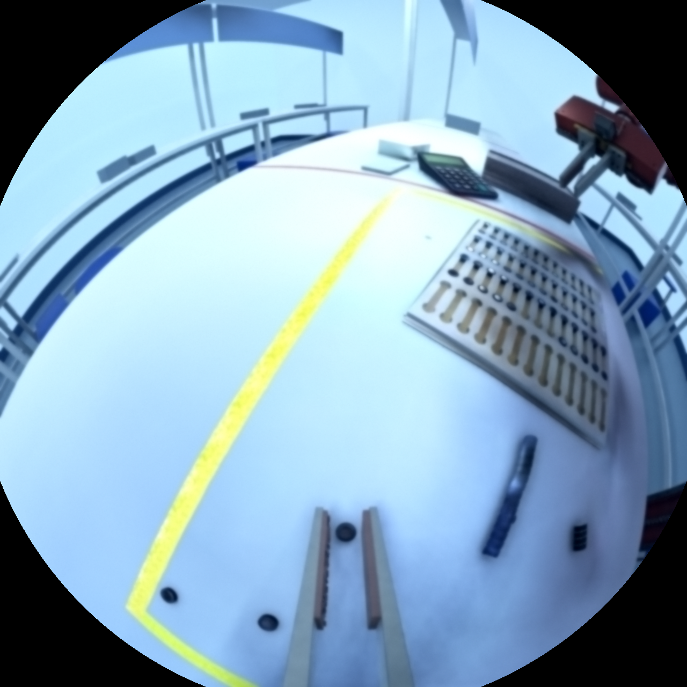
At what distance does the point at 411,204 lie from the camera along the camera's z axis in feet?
1.032

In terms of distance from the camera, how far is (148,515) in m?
0.103

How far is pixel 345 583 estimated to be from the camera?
0.303 ft

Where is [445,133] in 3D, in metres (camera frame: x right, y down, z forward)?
(0.518, -1.062, 0.911)

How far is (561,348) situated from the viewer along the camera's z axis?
0.556 feet

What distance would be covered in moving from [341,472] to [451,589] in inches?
3.94

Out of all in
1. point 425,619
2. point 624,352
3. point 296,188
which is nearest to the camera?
point 425,619

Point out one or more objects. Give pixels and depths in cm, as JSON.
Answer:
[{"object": "slotted board", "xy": [502, 330], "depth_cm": 18.5}, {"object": "small pale box", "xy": [407, 146], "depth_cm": 43.8}, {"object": "black calculator", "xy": [452, 176], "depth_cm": 36.8}]

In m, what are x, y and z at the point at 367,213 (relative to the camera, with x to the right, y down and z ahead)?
(0.031, -0.164, 0.292)

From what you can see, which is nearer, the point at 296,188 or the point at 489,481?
the point at 489,481

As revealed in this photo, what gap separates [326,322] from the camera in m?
0.190

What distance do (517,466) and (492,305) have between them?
0.443 feet

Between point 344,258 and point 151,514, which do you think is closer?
point 151,514

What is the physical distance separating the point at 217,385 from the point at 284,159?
0.544 m

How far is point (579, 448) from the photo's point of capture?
12.4 cm

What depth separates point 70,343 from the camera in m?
0.177

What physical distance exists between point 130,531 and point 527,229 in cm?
57.3

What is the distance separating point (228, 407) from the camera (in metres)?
0.150
